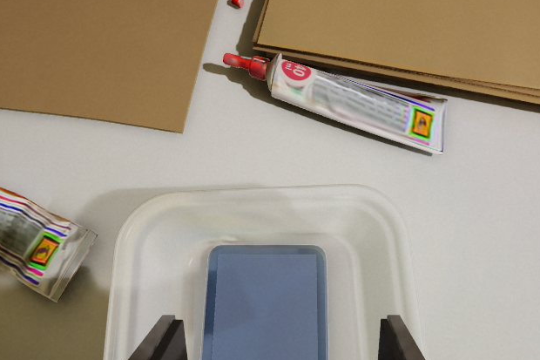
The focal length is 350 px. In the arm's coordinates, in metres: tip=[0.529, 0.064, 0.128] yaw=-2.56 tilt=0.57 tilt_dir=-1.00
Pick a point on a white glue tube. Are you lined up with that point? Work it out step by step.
White glue tube: pixel (14, 246)
Spot straight below the gripper: (287, 334)
Gap right in the picture ≈ -0.152 m
Gap up in the picture ≈ 0.045 m
Picture right, in the arm's axes = (cos(yaw), sin(yaw)) = (cos(-2.56), sin(-2.56)) = (-0.836, -0.549)
Picture up, in the arm's axes = (-sin(yaw), cos(yaw)) = (0.549, -0.836)
Move = gap right × picture right + gap up × picture up = -0.152 × (-0.836, -0.549) + 0.045 × (0.549, -0.836) = (0.152, 0.046) m
New position = tip + move = (0.529, 0.064) + (0.152, 0.046) = (0.681, 0.110) m
Length of the move = √(0.152² + 0.046²) = 0.159 m
Lined up (within 0.02 m)? 0.159 ≥ 0.02, so no
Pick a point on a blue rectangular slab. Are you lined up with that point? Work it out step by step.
Blue rectangular slab: pixel (278, 288)
Spot straight below the gripper: (287, 334)
Gap right in the picture ≈ -0.005 m
Gap up in the picture ≈ 0.021 m
Picture right, in the arm's axes = (cos(yaw), sin(yaw)) = (cos(-2.56), sin(-2.56)) = (-0.836, -0.549)
Picture up, in the arm's axes = (-sin(yaw), cos(yaw)) = (0.549, -0.836)
Move = gap right × picture right + gap up × picture up = -0.005 × (-0.836, -0.549) + 0.021 × (0.549, -0.836) = (0.016, -0.015) m
New position = tip + move = (0.529, 0.064) + (0.016, -0.015) = (0.545, 0.049) m
Length of the move = √(0.016² + (-0.015)²) = 0.022 m
Lined up (within 0.02 m)? 0.022 ≥ 0.02, so no
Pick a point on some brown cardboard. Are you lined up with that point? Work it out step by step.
Brown cardboard: pixel (350, 64)
Spot straight below the gripper: (287, 334)
Gap right in the picture ≈ 0.037 m
Gap up in the picture ≈ 0.158 m
Picture right, in the arm's axes = (cos(yaw), sin(yaw)) = (cos(-2.56), sin(-2.56)) = (-0.836, -0.549)
Picture up, in the arm's axes = (-sin(yaw), cos(yaw)) = (0.549, -0.836)
Move = gap right × picture right + gap up × picture up = 0.037 × (-0.836, -0.549) + 0.158 × (0.549, -0.836) = (0.056, -0.152) m
New position = tip + move = (0.529, 0.064) + (0.056, -0.152) = (0.585, -0.088) m
Length of the move = √(0.056² + (-0.152)²) = 0.162 m
Lined up (within 0.02 m)? 0.162 ≥ 0.02, so no
